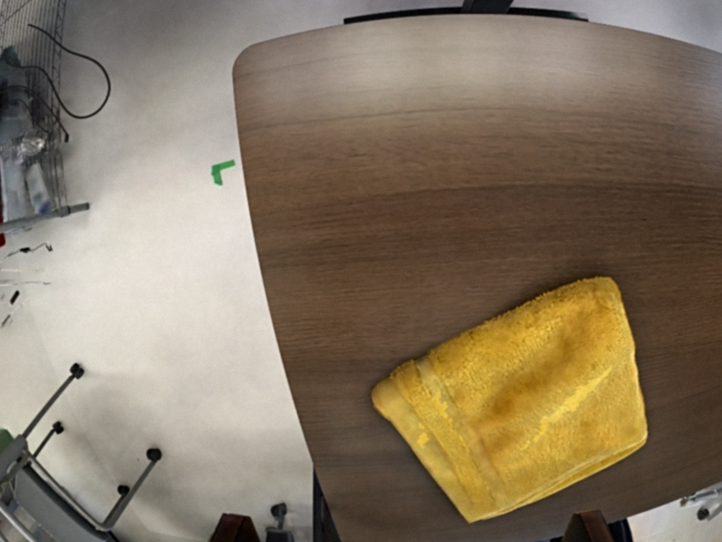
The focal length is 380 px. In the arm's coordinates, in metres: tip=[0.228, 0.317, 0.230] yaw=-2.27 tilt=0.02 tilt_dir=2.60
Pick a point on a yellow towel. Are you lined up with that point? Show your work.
Yellow towel: pixel (537, 382)
Spot straight below the gripper: (406, 322)
Gap right in the picture ≈ 0.082 m
Gap up in the picture ≈ -0.030 m
Picture right, in the arm's axes = (cos(yaw), sin(yaw)) = (cos(-2.27), sin(-2.27)) = (-0.644, -0.765)
Picture up, in the arm's axes = (-sin(yaw), cos(yaw)) = (0.765, -0.644)
Move = gap right × picture right + gap up × picture up = 0.082 × (-0.644, -0.765) + (-0.030) × (0.765, -0.644) = (-0.076, -0.043) m
New position = tip + move = (0.228, 0.317) + (-0.076, -0.043) = (0.152, 0.274) m
Length of the move = √((-0.076)² + (-0.043)²) = 0.087 m
Lined up (within 0.02 m)? 0.087 ≥ 0.02, so no
